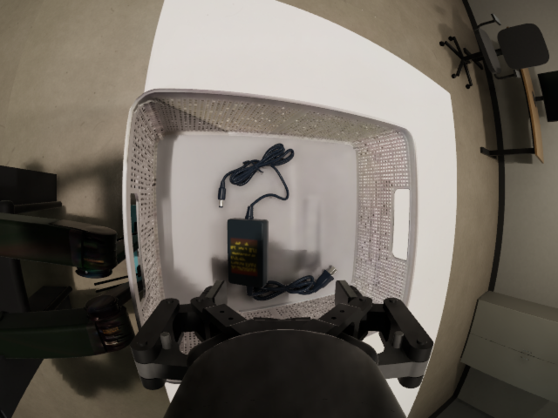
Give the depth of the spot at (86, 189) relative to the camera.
roughly 841mm

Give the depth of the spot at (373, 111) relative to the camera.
roughly 443mm

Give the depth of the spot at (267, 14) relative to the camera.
roughly 343mm

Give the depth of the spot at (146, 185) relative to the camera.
roughly 262mm

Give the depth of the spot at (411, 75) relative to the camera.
roughly 495mm

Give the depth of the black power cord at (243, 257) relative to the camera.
roughly 317mm

